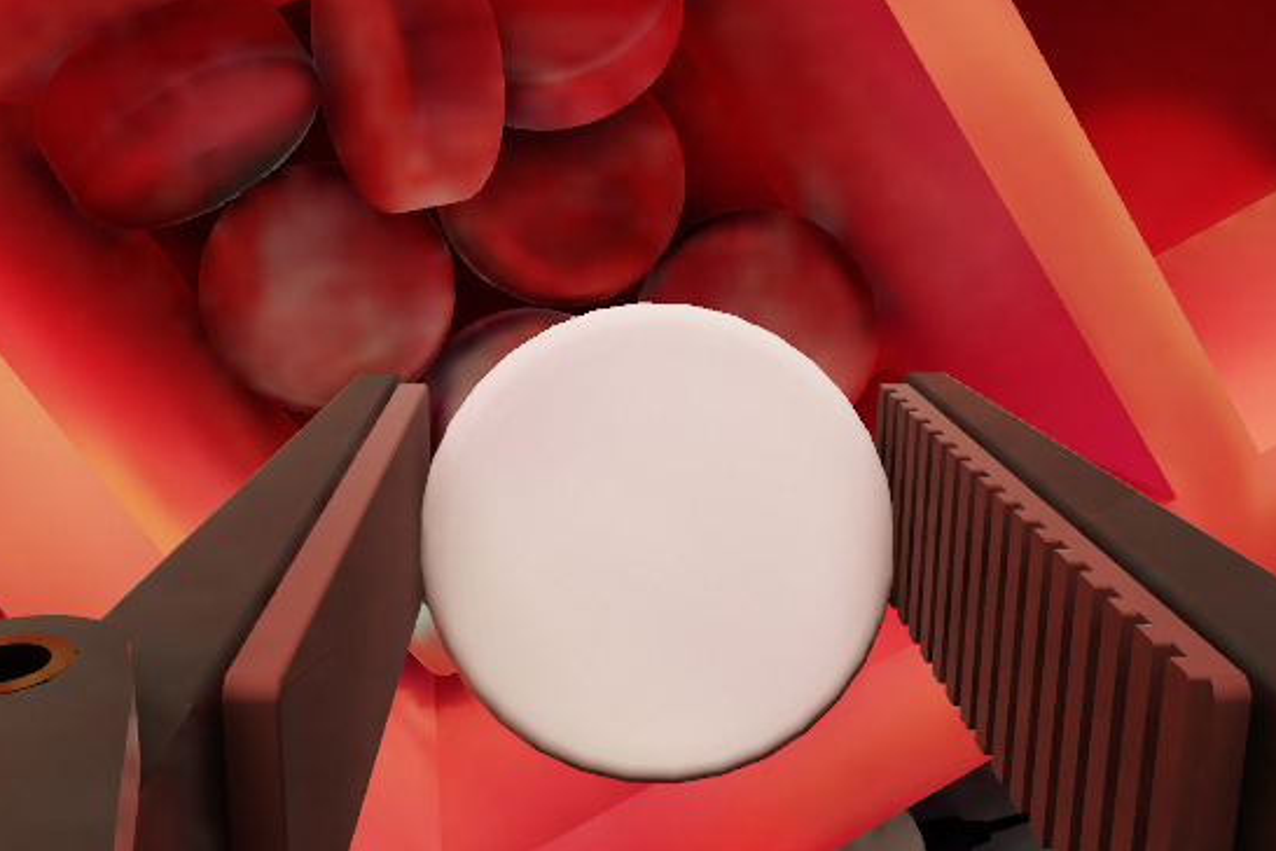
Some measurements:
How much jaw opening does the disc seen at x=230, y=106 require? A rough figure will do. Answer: 5 centimeters
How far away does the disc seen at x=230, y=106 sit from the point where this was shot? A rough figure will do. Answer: 21 centimeters
